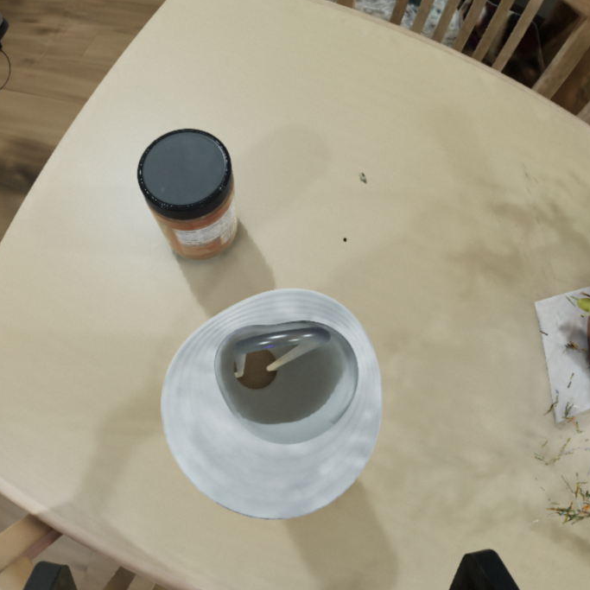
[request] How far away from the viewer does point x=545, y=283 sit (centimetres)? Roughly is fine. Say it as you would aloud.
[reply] forty-six centimetres
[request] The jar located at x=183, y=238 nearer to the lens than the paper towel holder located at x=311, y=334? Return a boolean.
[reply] false
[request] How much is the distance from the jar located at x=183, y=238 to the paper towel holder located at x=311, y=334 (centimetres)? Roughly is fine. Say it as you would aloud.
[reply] twenty-five centimetres
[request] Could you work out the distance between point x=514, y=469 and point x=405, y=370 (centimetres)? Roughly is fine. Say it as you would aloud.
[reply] eighteen centimetres
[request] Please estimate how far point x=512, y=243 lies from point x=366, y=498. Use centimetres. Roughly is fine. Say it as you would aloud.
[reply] thirty-two centimetres
